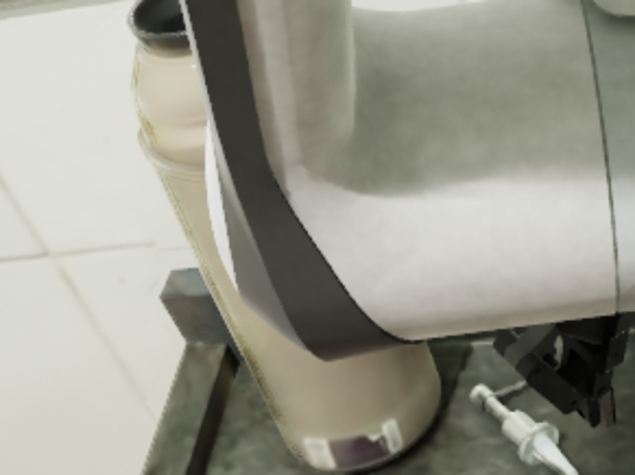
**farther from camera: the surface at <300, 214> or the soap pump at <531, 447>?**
Looks like the soap pump at <531, 447>.

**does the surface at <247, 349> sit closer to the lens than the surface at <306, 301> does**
no

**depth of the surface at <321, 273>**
Looks like 312 millimeters.

